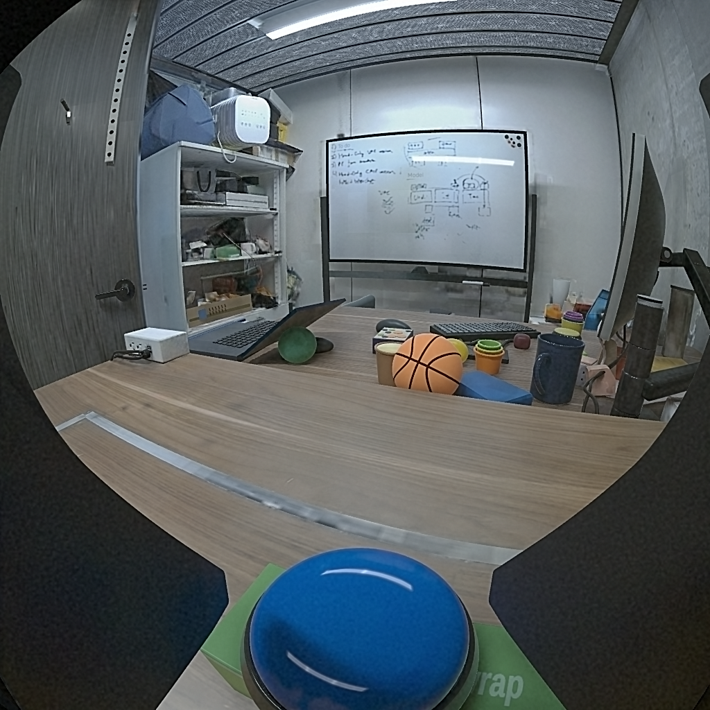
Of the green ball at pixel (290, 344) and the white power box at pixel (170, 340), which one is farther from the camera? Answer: The green ball
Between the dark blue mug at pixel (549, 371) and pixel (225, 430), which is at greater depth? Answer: The dark blue mug at pixel (549, 371)
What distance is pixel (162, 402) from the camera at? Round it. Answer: 44 centimeters
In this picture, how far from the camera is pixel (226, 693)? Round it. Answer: 11 centimeters
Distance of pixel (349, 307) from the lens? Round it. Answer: 131 centimeters
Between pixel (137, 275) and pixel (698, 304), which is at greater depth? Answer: Pixel (137, 275)
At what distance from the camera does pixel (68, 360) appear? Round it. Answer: 112 centimeters
